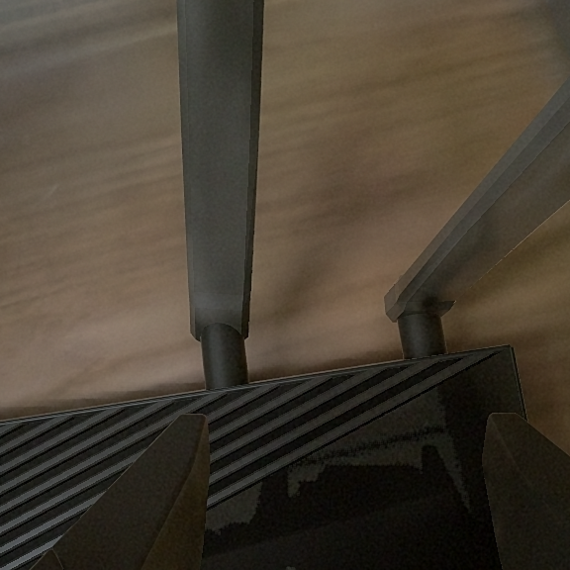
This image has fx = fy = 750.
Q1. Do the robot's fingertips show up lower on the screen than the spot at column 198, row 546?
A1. No

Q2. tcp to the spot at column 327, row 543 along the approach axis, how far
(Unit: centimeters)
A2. 2.9 cm

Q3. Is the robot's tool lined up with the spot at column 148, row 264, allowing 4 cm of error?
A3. No

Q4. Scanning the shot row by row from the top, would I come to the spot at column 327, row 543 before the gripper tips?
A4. No

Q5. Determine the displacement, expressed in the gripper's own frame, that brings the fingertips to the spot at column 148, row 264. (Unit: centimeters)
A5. 5.3 cm to the left, 2.4 cm down, 11.1 cm forward

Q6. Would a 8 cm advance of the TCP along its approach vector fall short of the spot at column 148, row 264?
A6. Yes

